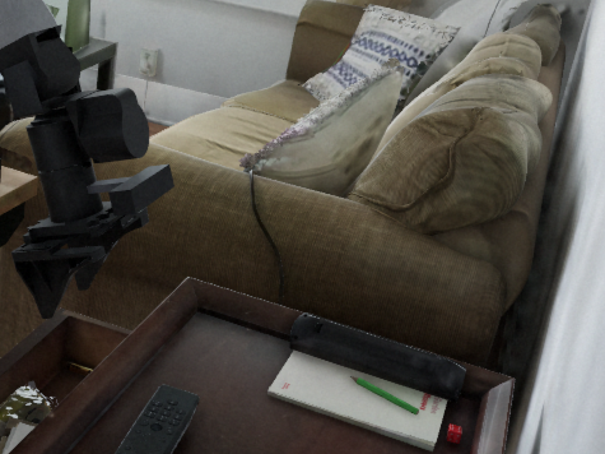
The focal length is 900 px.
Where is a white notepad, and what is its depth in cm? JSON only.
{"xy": [338, 393], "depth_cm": 102.3}
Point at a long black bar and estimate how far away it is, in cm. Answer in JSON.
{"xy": [359, 358], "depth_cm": 106.6}
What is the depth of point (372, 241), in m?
1.357
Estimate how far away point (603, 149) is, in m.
1.186
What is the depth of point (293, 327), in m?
1.103
